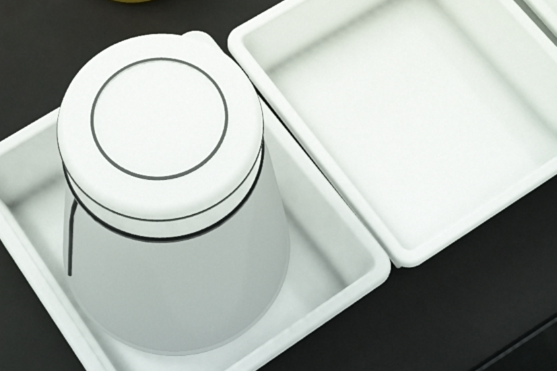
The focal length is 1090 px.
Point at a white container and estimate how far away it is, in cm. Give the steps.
Pixel: (123, 113)
Edge pixels: (160, 34), (160, 243)
Size in pixels = 243 - 34 = 209 px
True size ~ 9.9 cm
Distance = focal length * true size / size in pixels = 1090 * 9.9 / 209 = 51.6 cm
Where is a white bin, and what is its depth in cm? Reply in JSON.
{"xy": [395, 101], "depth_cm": 69.3}
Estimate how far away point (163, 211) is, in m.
0.480
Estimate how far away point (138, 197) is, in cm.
48.0
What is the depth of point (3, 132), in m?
0.688
